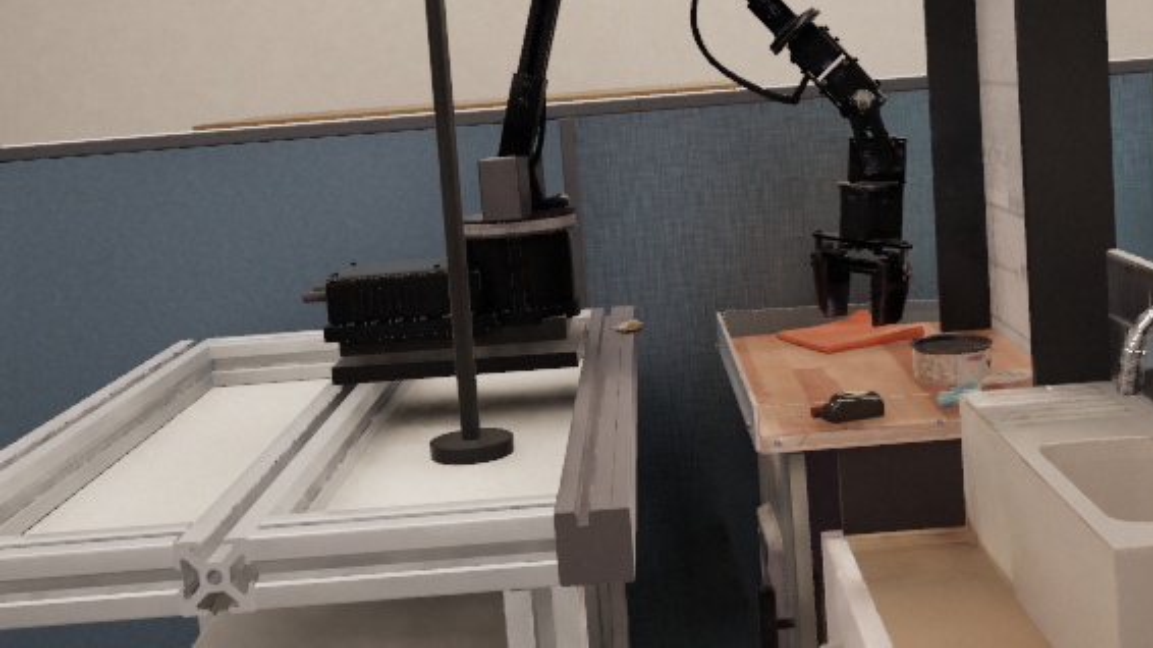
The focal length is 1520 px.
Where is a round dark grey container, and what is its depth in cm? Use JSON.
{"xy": [962, 353], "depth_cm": 122.5}
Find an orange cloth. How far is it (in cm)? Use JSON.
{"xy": [821, 339], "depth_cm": 142.9}
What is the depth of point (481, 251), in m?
1.190
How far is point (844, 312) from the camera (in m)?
1.225
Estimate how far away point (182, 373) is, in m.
1.324
